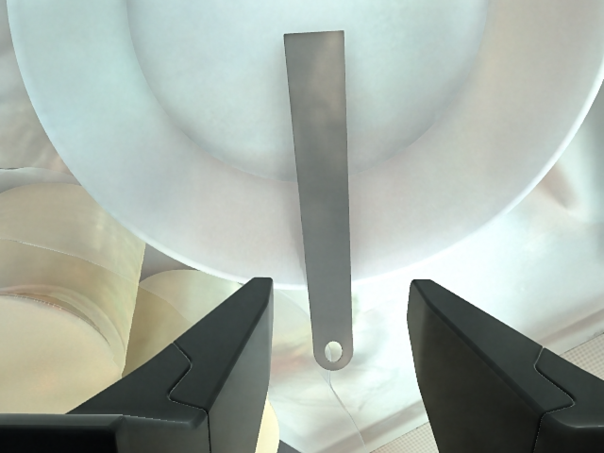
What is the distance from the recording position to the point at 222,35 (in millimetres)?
159

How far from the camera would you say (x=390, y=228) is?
6.86 inches

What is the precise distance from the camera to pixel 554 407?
0.204 feet

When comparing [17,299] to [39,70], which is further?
[17,299]

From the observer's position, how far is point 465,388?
0.266 ft

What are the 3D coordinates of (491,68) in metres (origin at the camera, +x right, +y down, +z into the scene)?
(0.059, -0.049, 0.166)

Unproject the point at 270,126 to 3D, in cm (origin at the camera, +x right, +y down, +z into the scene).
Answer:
(-1.0, -3.3, 17.7)

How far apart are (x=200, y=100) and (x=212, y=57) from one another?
1.4 cm

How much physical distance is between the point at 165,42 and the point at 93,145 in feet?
0.131

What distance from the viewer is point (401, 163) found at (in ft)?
0.605

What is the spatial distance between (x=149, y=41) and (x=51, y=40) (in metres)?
0.036

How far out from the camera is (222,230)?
16.8cm

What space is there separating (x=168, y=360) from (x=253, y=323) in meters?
0.017

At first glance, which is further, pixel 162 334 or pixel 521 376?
pixel 162 334

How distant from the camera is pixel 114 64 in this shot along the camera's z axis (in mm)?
151

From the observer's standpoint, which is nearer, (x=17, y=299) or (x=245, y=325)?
(x=245, y=325)

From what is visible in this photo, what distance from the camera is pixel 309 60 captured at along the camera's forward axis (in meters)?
0.162
